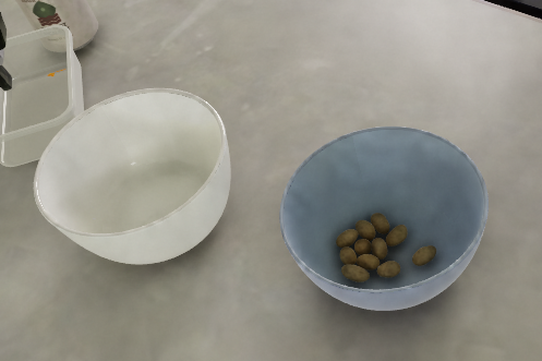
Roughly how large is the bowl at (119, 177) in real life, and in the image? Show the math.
Physical span ≈ 15.8 cm
Edge pixels: (34, 176), (230, 176)
Span in the image = 230 − 34 = 196 px
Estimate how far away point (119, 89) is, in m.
0.72
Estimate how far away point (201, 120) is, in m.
0.59
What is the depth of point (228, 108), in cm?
67.6
